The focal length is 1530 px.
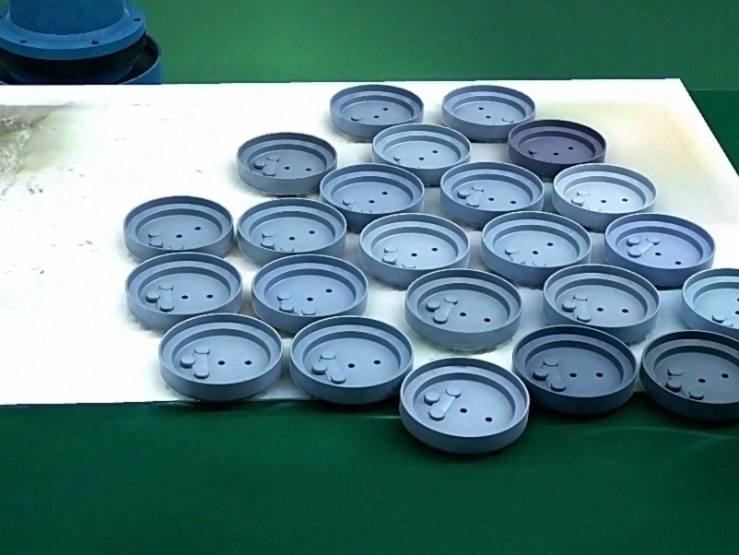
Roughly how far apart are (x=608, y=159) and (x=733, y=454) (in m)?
0.306

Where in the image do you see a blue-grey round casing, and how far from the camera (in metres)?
(568, 291), 0.857 metres

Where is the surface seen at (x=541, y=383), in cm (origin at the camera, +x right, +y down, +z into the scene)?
(8.8, 5.4, 78.2)

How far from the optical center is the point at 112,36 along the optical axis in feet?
4.316

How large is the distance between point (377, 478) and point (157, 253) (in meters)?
0.218

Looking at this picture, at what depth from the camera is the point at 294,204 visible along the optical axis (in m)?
0.920

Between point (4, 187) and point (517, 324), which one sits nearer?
point (517, 324)

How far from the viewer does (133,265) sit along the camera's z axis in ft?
2.869

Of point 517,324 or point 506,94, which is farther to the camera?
point 506,94

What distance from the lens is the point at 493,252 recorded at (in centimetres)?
87.1

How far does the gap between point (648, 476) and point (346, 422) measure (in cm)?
14.9

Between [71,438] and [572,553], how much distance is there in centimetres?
24.6

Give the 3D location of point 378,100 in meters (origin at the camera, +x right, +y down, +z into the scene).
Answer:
(0.006, -0.123, 1.058)

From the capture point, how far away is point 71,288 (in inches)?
33.57

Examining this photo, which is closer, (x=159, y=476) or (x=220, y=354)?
(x=159, y=476)

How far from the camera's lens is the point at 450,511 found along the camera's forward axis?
2.312 feet

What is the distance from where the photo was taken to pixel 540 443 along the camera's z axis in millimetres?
749

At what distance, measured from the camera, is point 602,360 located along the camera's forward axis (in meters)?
0.800
